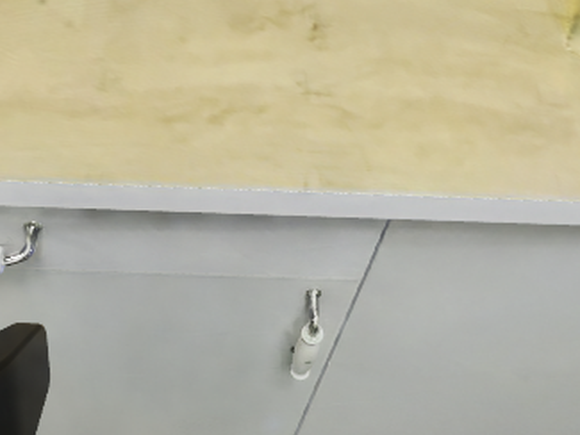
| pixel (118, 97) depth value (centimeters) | 49 |
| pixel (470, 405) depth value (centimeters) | 92 |
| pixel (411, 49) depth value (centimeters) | 53 |
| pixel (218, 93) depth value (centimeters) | 50 |
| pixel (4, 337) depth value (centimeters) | 10 |
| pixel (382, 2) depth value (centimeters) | 55 |
